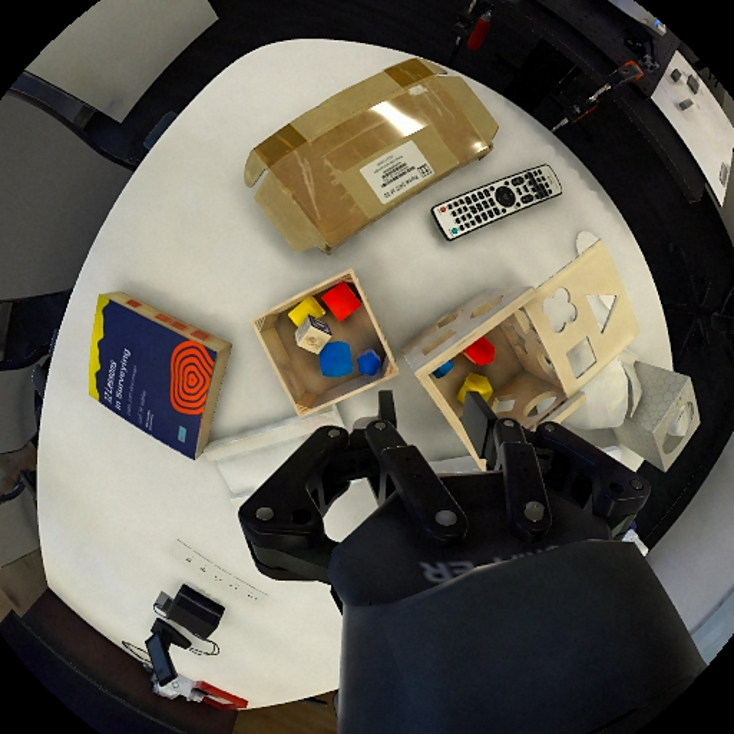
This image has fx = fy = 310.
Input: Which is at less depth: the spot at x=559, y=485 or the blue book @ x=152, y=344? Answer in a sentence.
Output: The spot at x=559, y=485 is closest.
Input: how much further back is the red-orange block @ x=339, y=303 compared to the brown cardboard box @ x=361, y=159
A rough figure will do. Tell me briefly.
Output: 7 cm more distance.
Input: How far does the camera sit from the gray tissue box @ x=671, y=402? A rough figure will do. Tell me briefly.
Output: Estimated at 29 cm.
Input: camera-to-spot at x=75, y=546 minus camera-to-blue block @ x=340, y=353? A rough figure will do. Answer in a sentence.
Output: I'd say 19 cm.
